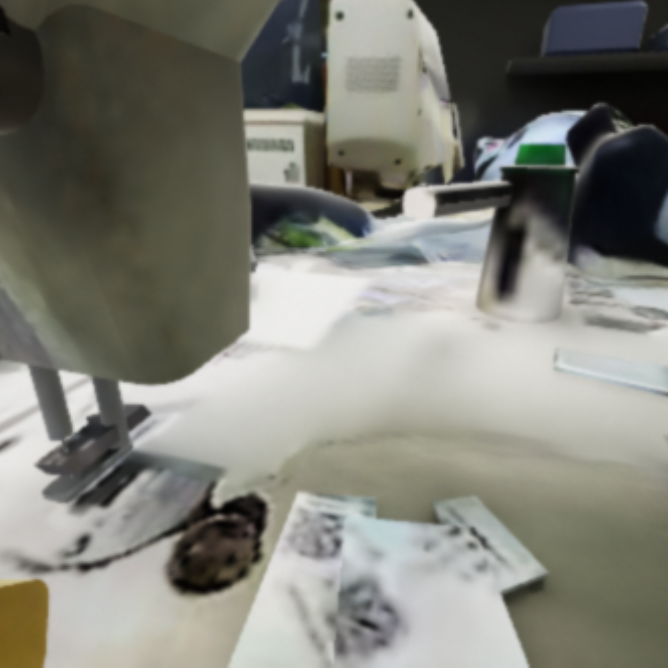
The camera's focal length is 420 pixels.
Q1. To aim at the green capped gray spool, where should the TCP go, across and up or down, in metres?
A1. Right: 0.125 meters, up: 0.106 meters.

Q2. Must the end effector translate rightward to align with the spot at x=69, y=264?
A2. Nope.

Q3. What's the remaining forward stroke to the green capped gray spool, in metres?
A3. ~0.225 meters.

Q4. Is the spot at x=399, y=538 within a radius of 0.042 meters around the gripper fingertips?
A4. Nope.

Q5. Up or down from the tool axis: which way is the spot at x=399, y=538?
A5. Down.

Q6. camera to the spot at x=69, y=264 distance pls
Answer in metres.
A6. ~0.089 meters.

